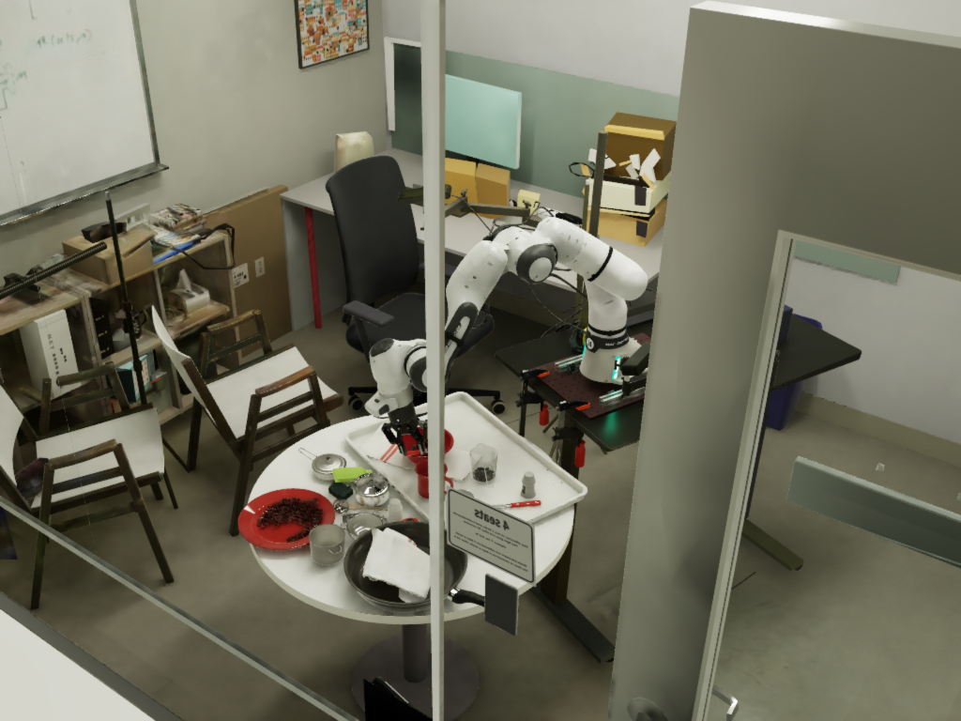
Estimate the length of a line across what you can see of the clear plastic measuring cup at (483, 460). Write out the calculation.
Physical span ≈ 11.8 cm
Opposite edges: (483, 443), (483, 483)
Span in pixels = 483 - 443 = 40 px
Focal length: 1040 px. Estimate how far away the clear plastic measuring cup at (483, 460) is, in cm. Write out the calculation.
Distance = focal length · physical span / span in pixels = 1040 · 11.8 / 40 = 306.8 cm
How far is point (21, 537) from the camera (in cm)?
387.4
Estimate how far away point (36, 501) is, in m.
3.463
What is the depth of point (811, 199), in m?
1.376
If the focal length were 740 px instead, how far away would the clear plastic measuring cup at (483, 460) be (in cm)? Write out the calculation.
Distance = focal length · physical span / span in pixels = 740 · 11.8 / 40 = 218.3 cm
